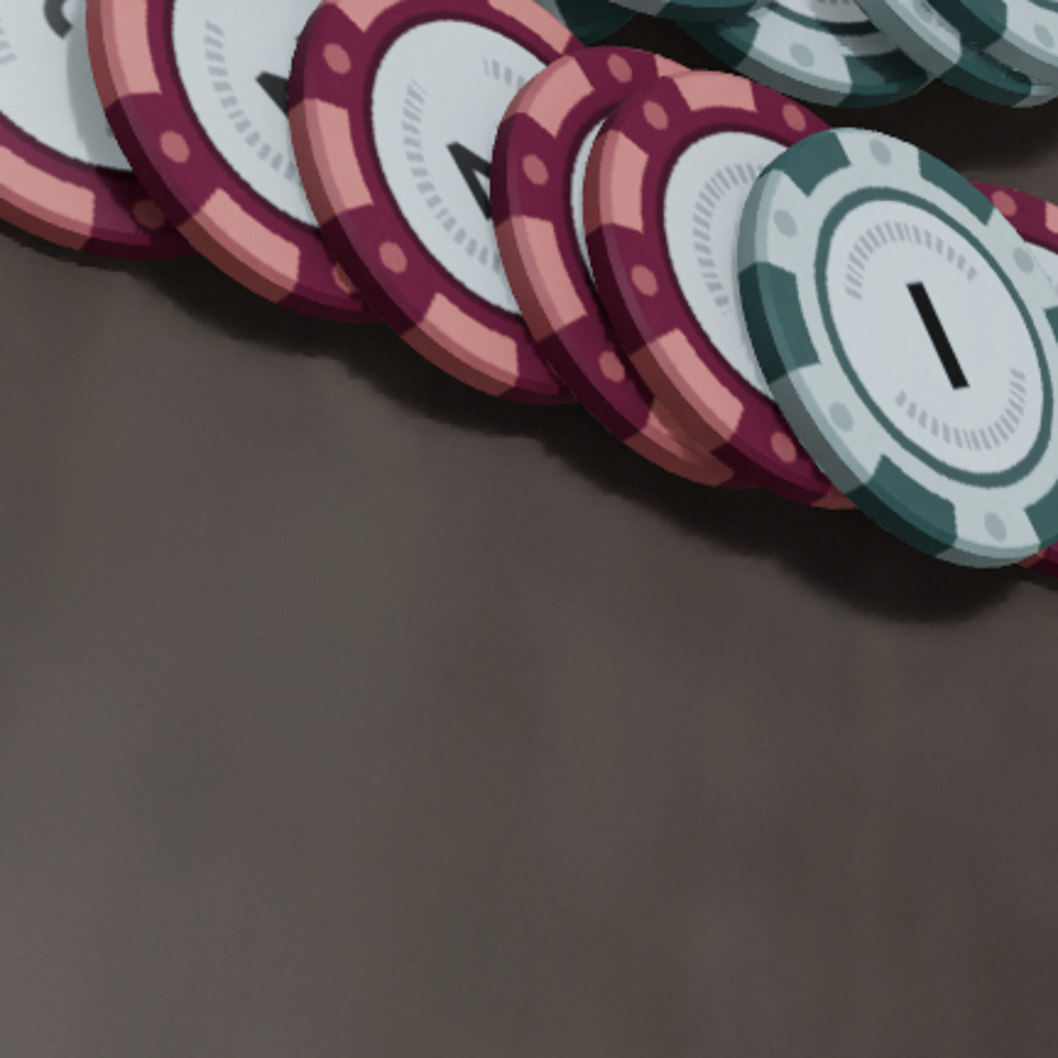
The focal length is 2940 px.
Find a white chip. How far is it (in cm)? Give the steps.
Pixel: (922, 366)
Endpoints: (794, 144), (1038, 550)
Size in pixels = sqrt((1038 - 794)^2 + (550 - 144)^2) = 474 px
Actual size ≈ 3.9 cm
Distance from the camera = focal length * actual size / size in pixels = 2940 * 3.9 / 474 = 24.2 cm
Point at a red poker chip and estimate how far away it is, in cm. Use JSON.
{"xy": [694, 128], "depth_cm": 24.4}
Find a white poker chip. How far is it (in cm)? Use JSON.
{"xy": [909, 15], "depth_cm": 25.9}
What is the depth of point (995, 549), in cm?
23.8
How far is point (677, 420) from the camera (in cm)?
23.2
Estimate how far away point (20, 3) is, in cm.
23.1
